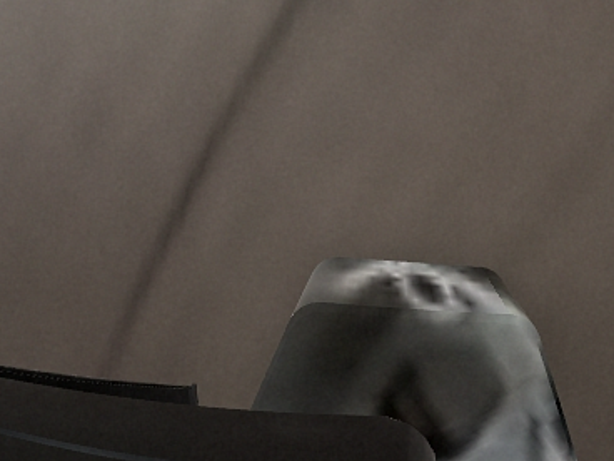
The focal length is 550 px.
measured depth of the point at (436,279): 11 cm
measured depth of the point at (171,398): 10 cm
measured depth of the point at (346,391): 9 cm
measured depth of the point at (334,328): 9 cm
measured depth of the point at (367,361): 9 cm
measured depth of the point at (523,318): 9 cm
